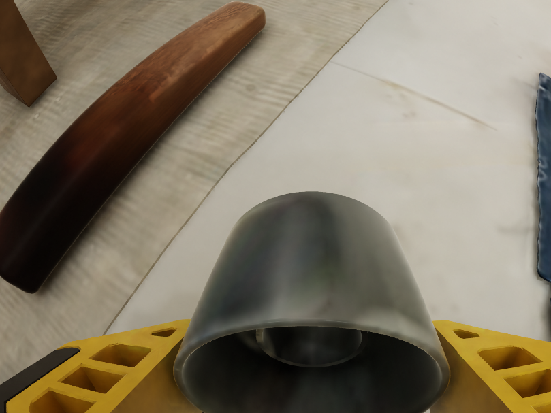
From the viewpoint of this photo, the curved reddish-brown bar at column 97, row 169 is 0.175 m away.
From the viewpoint of this photo, the small dark cup at column 274, row 295 is 0.060 m away.
From the viewpoint of this photo, the spot at column 11, row 170 is 0.223 m away.
From the viewpoint of this photo, the spot at column 527, row 199 is 0.174 m away.
From the viewpoint of this photo, the spot at column 381, row 310 is 0.057 m away.
From the viewpoint of this photo, the spot at column 426, row 285 is 0.160 m away.
